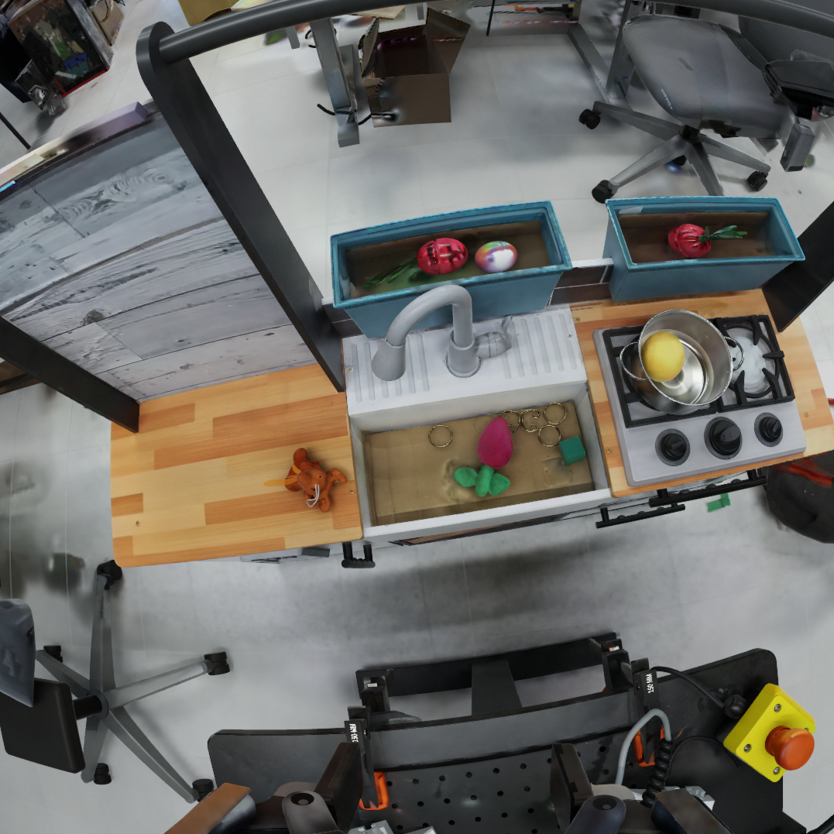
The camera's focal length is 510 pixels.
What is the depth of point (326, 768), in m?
0.131
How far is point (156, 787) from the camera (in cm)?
103.0
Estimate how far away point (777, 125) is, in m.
0.933
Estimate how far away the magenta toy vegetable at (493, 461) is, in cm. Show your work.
Actual size ≈ 9.0 cm
Edges: (474, 489), (511, 436)
Apparent size = √((511 - 474)² + (489 - 436)²) = 65 px
Distance = focal length · actual size / apparent size = 510 · 9.0 / 65 = 70.6 cm
